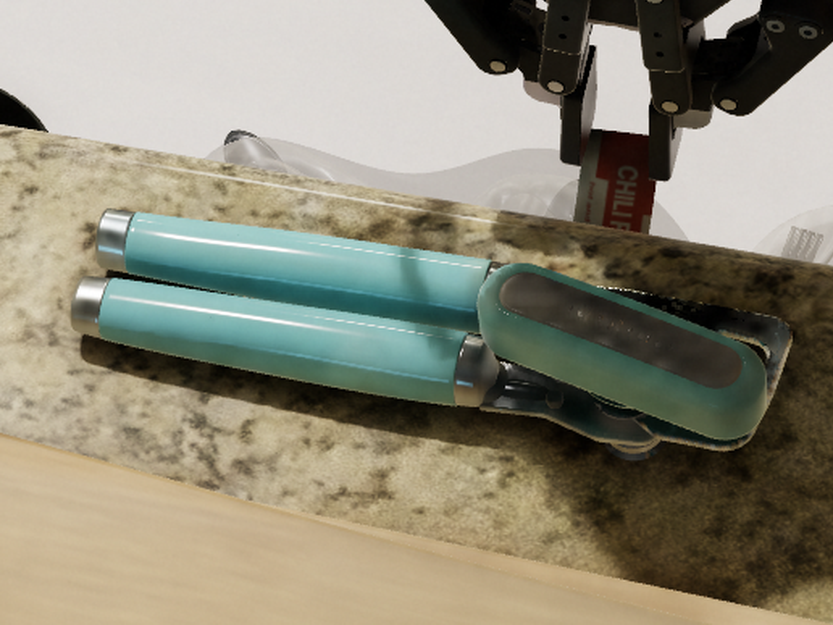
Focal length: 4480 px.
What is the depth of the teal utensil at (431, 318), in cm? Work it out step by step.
Physical size ≈ 4.7 cm
Edge pixels: (414, 400), (446, 253)
Size in pixels = √((446 − 414)² + (400 − 253)²) = 150 px
Depth = focal length × physical size ÷ size in pixels = 4480 × 4.7 ÷ 150 = 140.4 cm
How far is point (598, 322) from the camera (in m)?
1.294
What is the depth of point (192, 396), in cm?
133.7
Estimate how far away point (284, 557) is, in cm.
126.5
